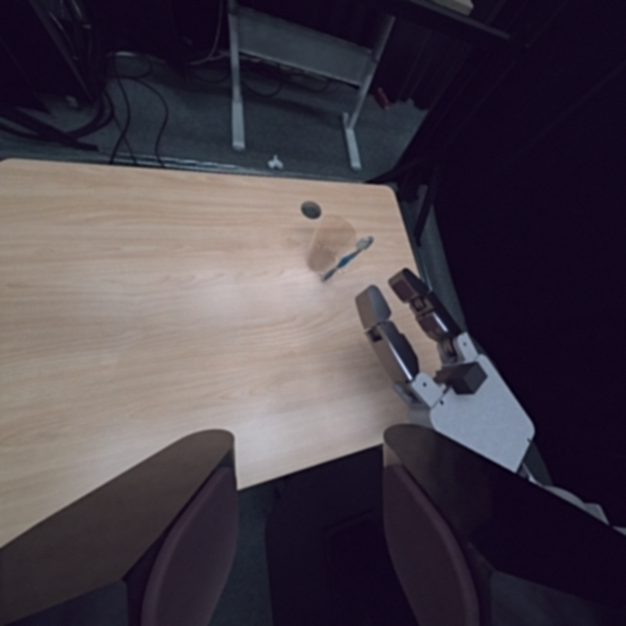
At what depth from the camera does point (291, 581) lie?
2.047 ft

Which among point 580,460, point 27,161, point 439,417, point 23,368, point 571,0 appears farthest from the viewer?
point 580,460

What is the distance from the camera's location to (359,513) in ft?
2.335

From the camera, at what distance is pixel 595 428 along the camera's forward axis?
3.503 ft

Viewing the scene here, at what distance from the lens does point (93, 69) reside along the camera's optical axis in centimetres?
107.4

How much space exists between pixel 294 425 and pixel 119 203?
0.514m

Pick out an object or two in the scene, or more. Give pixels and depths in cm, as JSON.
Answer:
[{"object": "clear cup", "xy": [329, 229], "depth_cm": 44.1}]

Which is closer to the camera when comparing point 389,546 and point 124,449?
point 389,546

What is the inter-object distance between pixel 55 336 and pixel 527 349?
1.764 meters

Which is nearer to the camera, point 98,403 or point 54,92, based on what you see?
point 98,403

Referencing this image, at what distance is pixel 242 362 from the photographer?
0.393 metres

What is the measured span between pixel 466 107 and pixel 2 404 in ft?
5.669

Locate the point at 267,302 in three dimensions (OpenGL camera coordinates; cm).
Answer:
(-8.9, 2.0, -43.3)

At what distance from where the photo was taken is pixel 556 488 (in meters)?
0.357

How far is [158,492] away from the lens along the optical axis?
2.09 inches

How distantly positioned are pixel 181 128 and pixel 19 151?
2.198 ft

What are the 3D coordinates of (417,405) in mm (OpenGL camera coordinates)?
(131, -115, -278)

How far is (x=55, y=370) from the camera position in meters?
0.324
